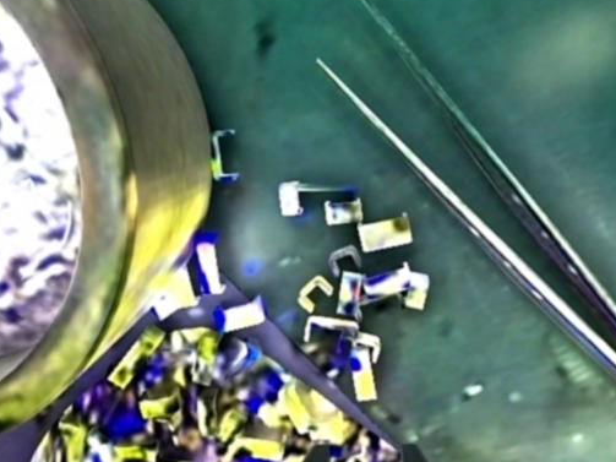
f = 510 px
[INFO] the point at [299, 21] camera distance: 11.5 cm
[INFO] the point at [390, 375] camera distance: 13.4 cm
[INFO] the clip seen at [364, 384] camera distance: 13.0 cm
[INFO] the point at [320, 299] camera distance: 13.1 cm
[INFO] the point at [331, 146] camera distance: 12.1 cm
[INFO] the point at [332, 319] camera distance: 13.0 cm
